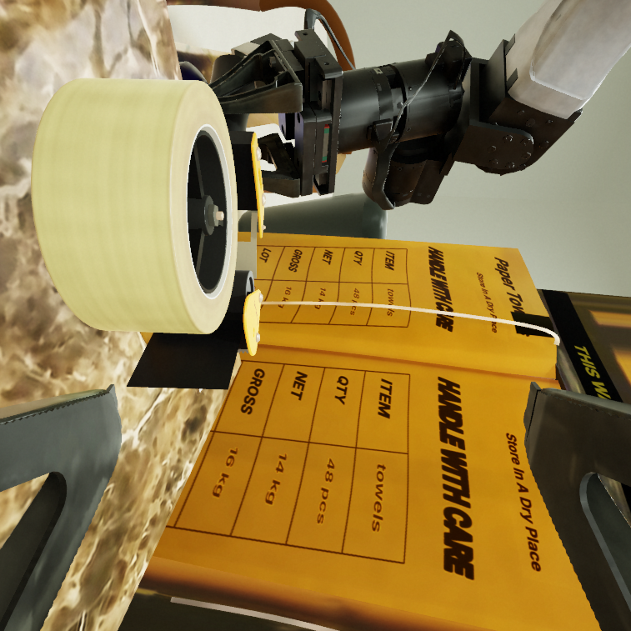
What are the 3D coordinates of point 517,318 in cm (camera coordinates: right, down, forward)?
(48.8, 0.6, 102.5)

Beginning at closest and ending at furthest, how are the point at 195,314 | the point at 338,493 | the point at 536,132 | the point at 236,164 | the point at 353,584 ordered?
the point at 195,314
the point at 236,164
the point at 536,132
the point at 353,584
the point at 338,493

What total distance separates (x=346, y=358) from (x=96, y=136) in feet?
2.902

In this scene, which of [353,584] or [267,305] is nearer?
[353,584]

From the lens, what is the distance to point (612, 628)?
6.1 centimetres

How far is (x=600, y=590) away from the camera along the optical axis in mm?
63

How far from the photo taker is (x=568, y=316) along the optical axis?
1086 millimetres

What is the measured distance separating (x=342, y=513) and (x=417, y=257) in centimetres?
82.8

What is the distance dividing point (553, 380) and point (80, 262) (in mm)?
1003

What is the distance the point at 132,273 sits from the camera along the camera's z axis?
0.501 feet

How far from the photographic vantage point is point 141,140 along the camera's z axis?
5.67 inches

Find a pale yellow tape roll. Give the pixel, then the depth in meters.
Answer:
(124, 201), 0.143 meters

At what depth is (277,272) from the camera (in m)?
1.251

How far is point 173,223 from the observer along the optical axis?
0.146 metres

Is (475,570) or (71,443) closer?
(71,443)

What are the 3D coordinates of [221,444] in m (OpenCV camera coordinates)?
(-0.184, 0.252, 0.828)

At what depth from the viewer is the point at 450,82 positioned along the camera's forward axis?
1.047 ft

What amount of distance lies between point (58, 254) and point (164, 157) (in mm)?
51
